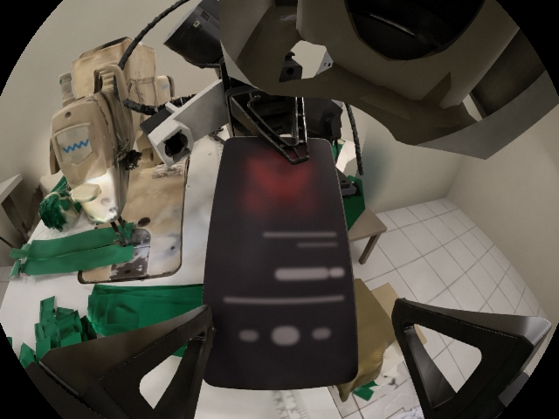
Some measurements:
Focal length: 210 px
[request] What's the depth to the long green strip near (76,246)? (in centimeters) Digits only.
[reply] 22.8
[request] Less than 8 cm from the camera: is that where the phone near (299,241) is?
[reply] no
[request] Need the camera-distance difference: the point at (397,227) minus the point at (310,37). (in centimeters) Digits only.
[reply] 143.8
